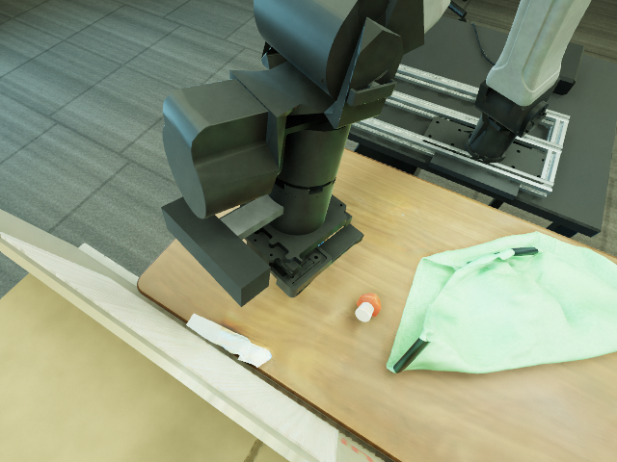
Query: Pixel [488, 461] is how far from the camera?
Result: It's 299 millimetres away.
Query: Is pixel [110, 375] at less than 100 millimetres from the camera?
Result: no
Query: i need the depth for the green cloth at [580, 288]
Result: Close to 380 millimetres.
